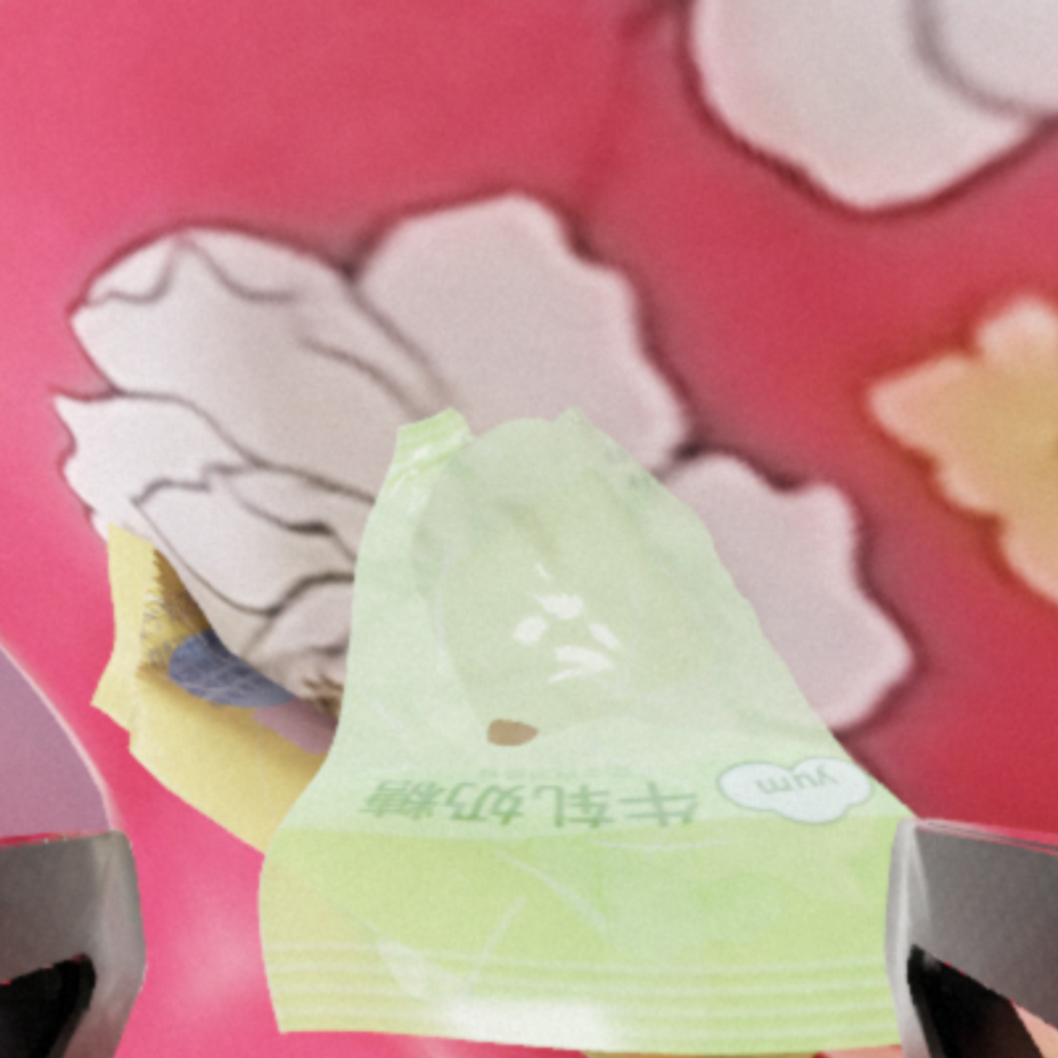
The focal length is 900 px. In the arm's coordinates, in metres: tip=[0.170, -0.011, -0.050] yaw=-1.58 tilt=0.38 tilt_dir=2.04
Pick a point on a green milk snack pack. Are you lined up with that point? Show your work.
Green milk snack pack: at (710, 874)
Going straight down, the gripper lands at: (622, 761)
Offset right in the image ≈ 0.011 m
Offset up in the image ≈ -0.011 m
Image right, in the arm's axes = (cos(yaw), sin(yaw)) = (cos(-1.58), sin(-1.58)) = (-0.009, -1.000)
Image up, in the arm's axes = (-sin(yaw), cos(yaw)) = (1.000, -0.009)
Move = offset right × image right + offset up × image up = 0.011 × (-0.009, -1.000) + (-0.011) × (1.000, -0.009) = (-0.011, -0.011) m
New position = tip + move = (0.170, -0.011) + (-0.011, -0.011) = (0.159, -0.022) m
Length of the move = √((-0.011)² + (-0.011)²) = 0.016 m
Lined up (within 0.02 m)? 0.016 < 0.02, so yes
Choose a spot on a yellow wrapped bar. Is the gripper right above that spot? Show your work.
Yellow wrapped bar: at (170, 673)
Going straight down, the gripper lands at: (622, 761)
Offset right in the image ≈ -0.061 m
Offset up in the image ≈ 0.001 m
Image right, in the arm's axes = (cos(yaw), sin(yaw)) = (cos(-1.58), sin(-1.58)) = (-0.009, -1.000)
Image up, in the arm's axes = (-sin(yaw), cos(yaw)) = (1.000, -0.009)
Move = offset right × image right + offset up × image up = -0.061 × (-0.009, -1.000) + 0.001 × (1.000, -0.009) = (0.002, 0.061) m
New position = tip + move = (0.170, -0.011) + (0.002, 0.061) = (0.172, 0.050) m
Length of the move = √(0.002² + 0.061²) = 0.061 m
Lined up (within 0.02 m)? 0.061 ≥ 0.02, so no
